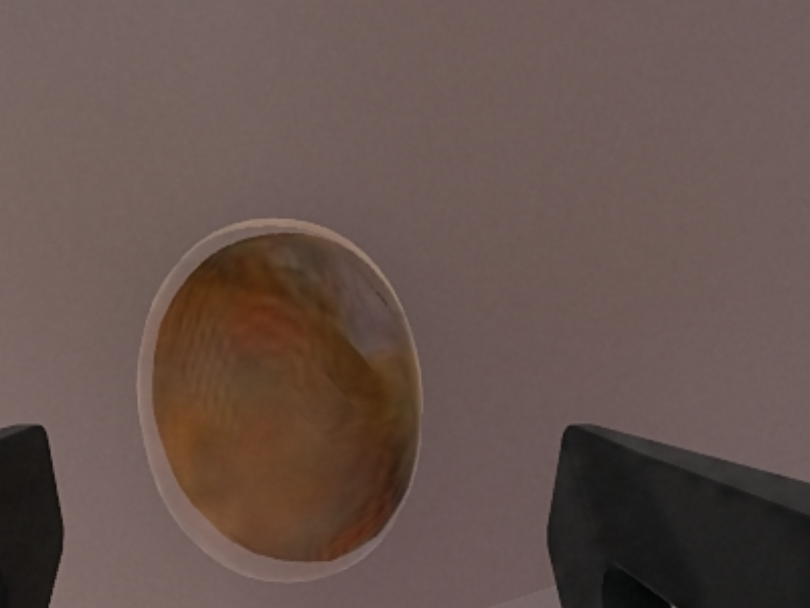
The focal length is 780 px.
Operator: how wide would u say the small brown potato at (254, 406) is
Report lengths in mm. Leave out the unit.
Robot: 30
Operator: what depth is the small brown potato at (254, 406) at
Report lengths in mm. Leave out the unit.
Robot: 80
